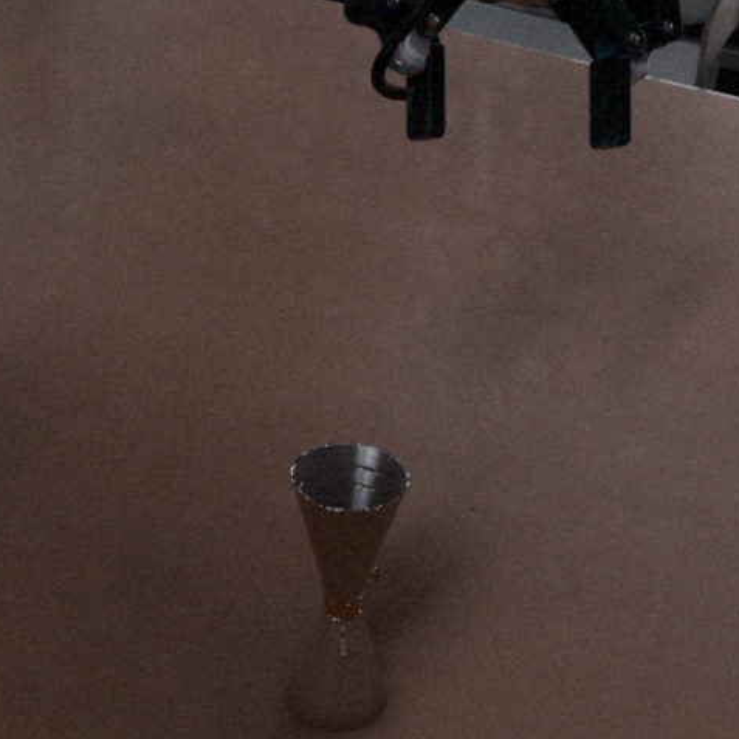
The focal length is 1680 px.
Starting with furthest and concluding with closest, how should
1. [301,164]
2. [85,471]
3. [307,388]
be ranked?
[301,164], [307,388], [85,471]

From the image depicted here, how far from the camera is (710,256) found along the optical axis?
3.654ft

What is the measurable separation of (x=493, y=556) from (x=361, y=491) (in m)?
0.148

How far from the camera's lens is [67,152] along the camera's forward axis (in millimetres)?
1197

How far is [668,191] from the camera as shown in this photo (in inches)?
47.20

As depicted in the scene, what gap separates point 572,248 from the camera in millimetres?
1112

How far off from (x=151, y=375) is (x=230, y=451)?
0.287 ft

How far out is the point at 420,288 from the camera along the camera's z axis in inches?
41.42

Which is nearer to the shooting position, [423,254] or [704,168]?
[423,254]

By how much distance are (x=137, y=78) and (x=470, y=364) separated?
481 mm

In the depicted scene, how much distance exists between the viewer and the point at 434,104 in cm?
67.0

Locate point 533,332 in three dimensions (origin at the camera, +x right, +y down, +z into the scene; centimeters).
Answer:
(9.9, -2.2, 101.3)

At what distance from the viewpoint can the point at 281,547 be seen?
818 millimetres

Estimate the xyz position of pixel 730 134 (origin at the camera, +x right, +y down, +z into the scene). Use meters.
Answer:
(0.280, -0.183, 1.297)

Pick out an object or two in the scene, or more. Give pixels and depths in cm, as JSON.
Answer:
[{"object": "silver double jigger", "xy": [330, 668], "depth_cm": 70.3}]

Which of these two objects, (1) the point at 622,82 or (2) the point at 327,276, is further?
(2) the point at 327,276

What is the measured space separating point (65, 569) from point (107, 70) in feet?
2.089

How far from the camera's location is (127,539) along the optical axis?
32.15 inches
